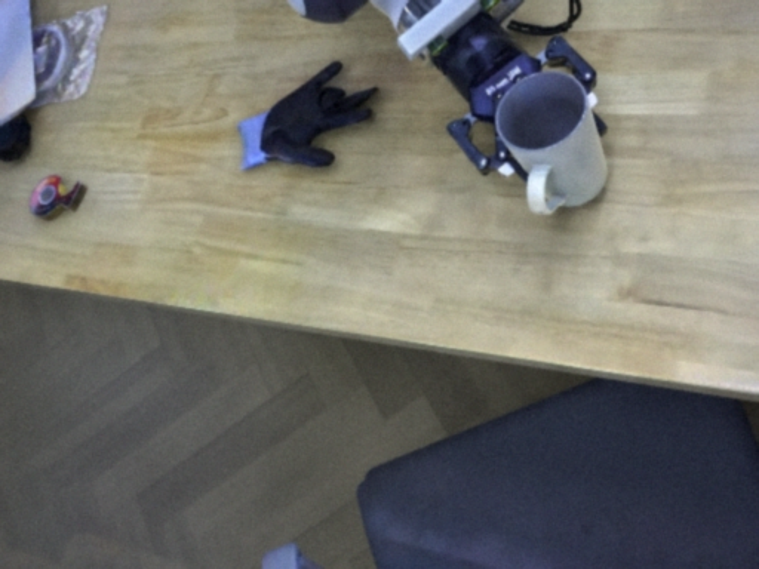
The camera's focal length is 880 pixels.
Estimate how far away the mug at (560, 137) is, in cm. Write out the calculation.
Physical size ≈ 7.8 cm
Opposite edges: (512, 154), (595, 126)
Size in pixels = √((595 - 512)² + (154 - 126)²) = 88 px
Distance from the camera = focal length · physical size / size in pixels = 880 · 7.8 / 88 = 78.0 cm
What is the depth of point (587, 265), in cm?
86.4
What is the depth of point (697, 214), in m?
0.84
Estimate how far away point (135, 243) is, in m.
1.13
